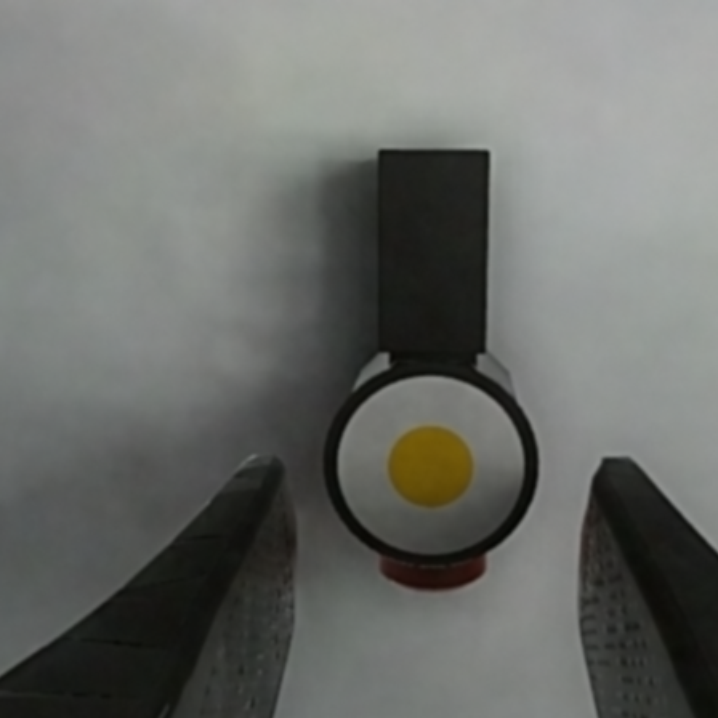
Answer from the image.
Work out which of the black handlebar accessory at 433,460 and the spot at 544,693 is closer to the camera.
The black handlebar accessory at 433,460.
How far away from the viewer does the spot at 653,58 sit, in centimeters?
13.8 cm.
In this photo, does the spot at 266,173 lie less than 6 cm from the point the shot was taken from? True or false?
False.
Say which is nearer to the lens: the spot at 180,568 or the spot at 112,18.
The spot at 180,568.
What is the distance between the camera and the spot at 284,526, in centimeters?
11.4 cm.
